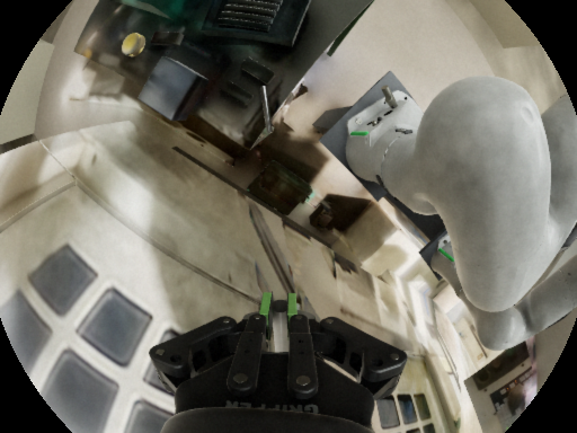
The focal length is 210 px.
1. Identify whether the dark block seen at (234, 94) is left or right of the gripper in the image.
Left
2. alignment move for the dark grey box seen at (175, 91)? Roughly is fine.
23 centimetres left / 32 centimetres up
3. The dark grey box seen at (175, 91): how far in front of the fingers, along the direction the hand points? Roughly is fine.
21 centimetres
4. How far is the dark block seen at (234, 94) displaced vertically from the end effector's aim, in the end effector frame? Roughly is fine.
32 centimetres up
